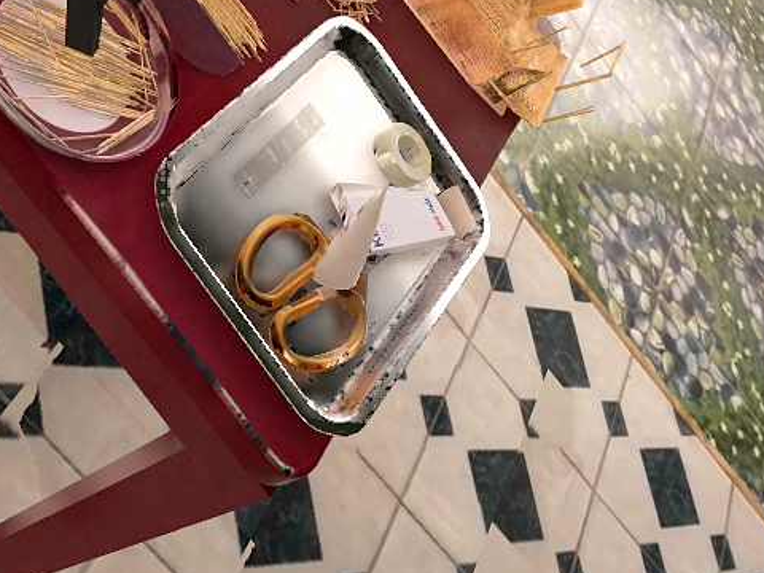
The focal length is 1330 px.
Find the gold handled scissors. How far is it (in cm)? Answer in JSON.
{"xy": [358, 300], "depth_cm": 90.0}
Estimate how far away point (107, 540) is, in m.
0.937
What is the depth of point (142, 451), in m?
0.928
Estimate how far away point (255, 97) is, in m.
0.900
